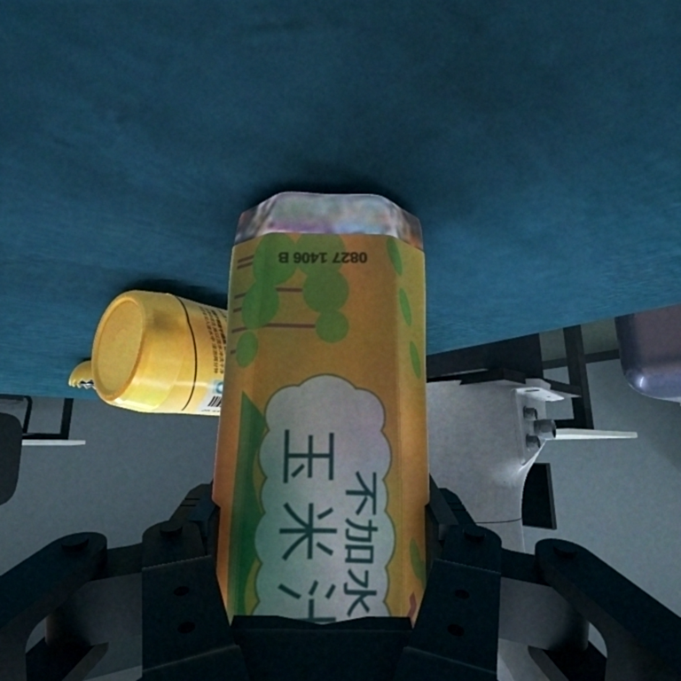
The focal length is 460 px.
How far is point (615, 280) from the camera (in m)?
0.21
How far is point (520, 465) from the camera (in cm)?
47.0
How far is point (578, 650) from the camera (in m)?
0.10
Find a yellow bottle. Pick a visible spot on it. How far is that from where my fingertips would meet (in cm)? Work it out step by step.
Where the fingertips would meet: at (324, 503), depth ≈ 14.7 cm
Yellow bottle: at (165, 366), depth ≈ 19.6 cm
Ahead = object depth − fingertip depth = 19.6 − 14.7 = 4.9 cm
Right of the fingertips ≈ -6.9 cm
Down from the fingertips ≈ -4.1 cm
Straight-line distance = √(ahead² + right² + down²) = √(4.9² + (-6.9)² + (-4.1)²) = 9.4 cm
